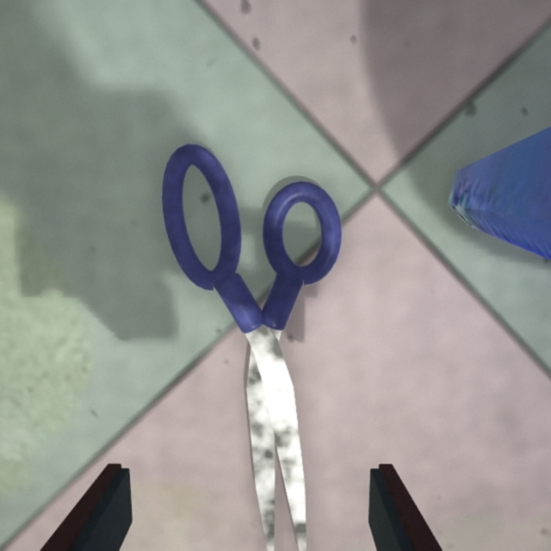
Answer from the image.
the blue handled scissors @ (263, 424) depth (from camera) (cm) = 21.1
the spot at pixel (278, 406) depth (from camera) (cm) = 20.7
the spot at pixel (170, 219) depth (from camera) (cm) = 19.3
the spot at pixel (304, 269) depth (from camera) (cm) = 19.7
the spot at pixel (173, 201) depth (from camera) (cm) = 19.2
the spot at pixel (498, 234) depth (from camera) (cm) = 17.1
